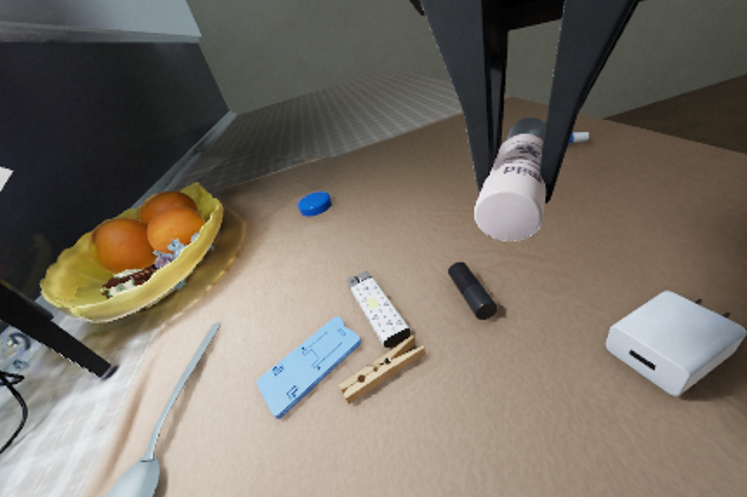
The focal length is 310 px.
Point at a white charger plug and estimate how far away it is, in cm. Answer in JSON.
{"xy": [702, 337], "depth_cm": 16.4}
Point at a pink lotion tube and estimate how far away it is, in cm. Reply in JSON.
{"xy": [508, 195], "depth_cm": 9.1}
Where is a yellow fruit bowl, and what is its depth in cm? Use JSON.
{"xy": [73, 268], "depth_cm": 40.1}
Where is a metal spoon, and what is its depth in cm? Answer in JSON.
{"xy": [141, 473], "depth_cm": 20.2}
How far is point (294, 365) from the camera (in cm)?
23.6
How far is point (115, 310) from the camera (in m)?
0.292
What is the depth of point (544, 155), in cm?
9.7
